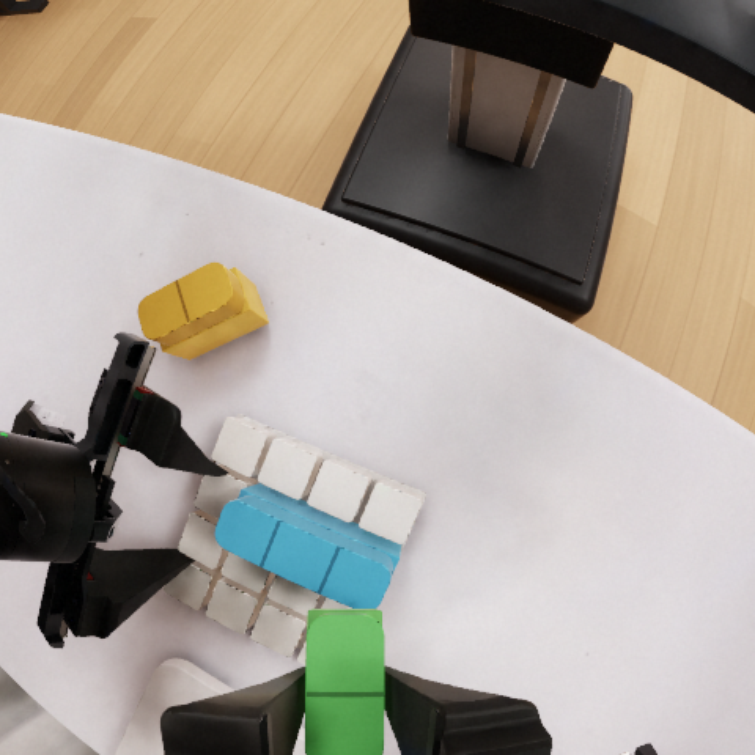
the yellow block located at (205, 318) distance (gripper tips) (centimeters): 19
